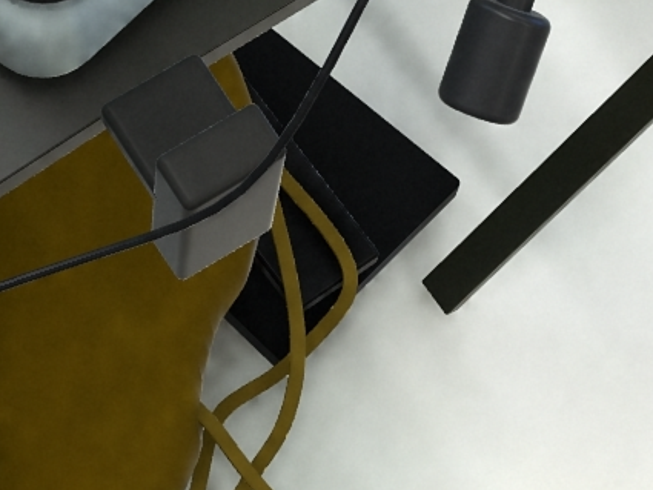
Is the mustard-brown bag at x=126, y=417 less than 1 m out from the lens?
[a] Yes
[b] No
b
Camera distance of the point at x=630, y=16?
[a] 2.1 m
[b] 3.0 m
a
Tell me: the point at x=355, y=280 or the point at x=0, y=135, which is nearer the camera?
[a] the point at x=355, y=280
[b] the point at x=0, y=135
b
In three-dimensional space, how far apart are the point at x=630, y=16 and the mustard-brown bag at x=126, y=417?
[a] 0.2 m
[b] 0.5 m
b
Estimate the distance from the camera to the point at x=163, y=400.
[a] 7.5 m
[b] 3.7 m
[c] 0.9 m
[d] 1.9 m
d
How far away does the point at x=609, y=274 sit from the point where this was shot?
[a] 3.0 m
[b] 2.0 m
b
